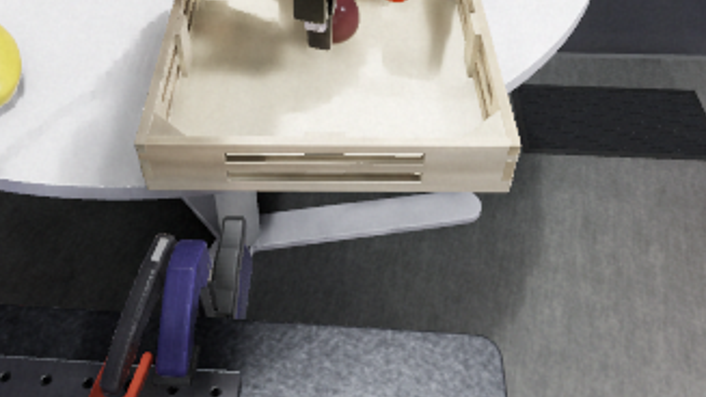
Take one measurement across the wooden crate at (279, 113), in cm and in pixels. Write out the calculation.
True size ≈ 28.2 cm
Edges: (155, 63), (498, 63)
Apparent size = 498 - 155 = 343 px
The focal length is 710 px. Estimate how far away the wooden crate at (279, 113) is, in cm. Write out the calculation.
Depth = focal length · true size / apparent size = 710 · 28.2 / 343 = 58.4 cm
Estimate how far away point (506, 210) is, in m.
1.47
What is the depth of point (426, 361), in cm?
43.9
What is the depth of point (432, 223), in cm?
142.2
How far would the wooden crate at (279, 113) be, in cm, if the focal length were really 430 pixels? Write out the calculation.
Depth = focal length · true size / apparent size = 430 · 28.2 / 343 = 35.4 cm
